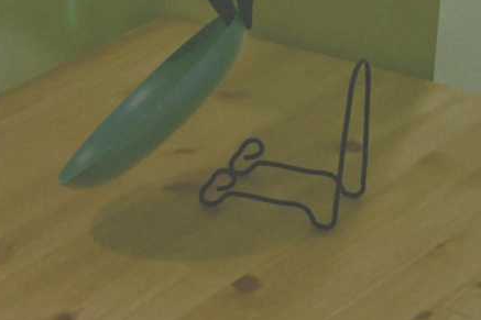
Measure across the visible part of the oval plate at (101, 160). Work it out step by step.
Physical size ≈ 17.7 cm
Opposite edges: (76, 190), (243, 23)
Size in the image = √((243 − 76)² + (190 − 23)²) = 236 px
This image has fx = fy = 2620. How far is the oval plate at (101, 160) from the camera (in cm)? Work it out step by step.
Distance = focal length × physical size / size in the image = 2620 × 17.7 / 236 = 196.5 cm
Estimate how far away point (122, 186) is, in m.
2.152
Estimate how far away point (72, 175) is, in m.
2.035
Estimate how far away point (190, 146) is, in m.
2.239
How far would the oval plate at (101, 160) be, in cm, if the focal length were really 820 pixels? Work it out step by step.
Distance = focal length × physical size / size in the image = 820 × 17.7 / 236 = 61.5 cm
